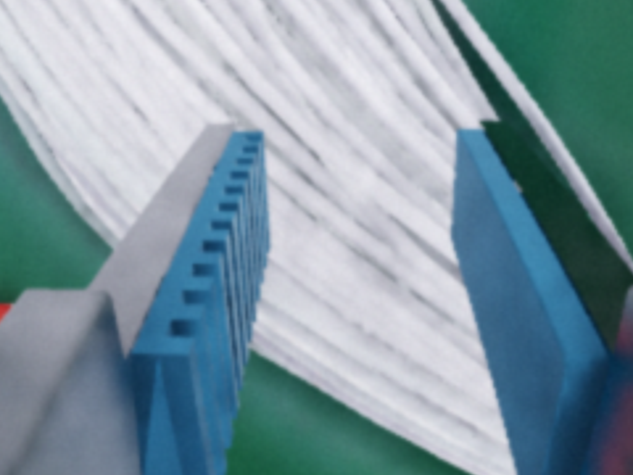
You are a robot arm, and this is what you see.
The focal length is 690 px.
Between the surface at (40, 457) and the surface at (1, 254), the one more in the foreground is the surface at (40, 457).
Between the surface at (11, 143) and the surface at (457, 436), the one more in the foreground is the surface at (457, 436).
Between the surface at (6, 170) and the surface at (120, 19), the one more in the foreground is the surface at (120, 19).
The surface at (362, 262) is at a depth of 144 mm.
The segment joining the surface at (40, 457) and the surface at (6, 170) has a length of 162 mm.
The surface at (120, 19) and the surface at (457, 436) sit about 118 mm from each other.
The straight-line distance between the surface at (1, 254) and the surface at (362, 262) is 101 mm.
